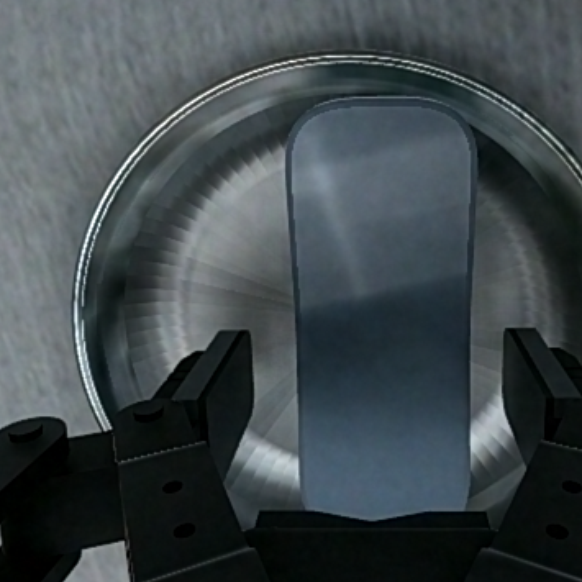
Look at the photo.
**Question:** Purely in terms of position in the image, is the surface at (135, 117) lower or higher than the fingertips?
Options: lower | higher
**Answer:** higher

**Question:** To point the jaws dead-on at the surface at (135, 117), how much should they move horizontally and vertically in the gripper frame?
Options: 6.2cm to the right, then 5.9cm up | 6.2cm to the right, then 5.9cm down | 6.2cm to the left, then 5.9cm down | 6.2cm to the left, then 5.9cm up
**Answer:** 6.2cm to the left, then 5.9cm up

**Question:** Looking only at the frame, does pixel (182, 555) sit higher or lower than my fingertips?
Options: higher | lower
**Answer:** lower

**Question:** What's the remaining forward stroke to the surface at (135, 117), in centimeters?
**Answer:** 1.8cm

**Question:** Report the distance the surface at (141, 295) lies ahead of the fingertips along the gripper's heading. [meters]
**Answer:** 0.013m

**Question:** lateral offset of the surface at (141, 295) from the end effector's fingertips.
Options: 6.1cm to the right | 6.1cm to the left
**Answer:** 6.1cm to the left

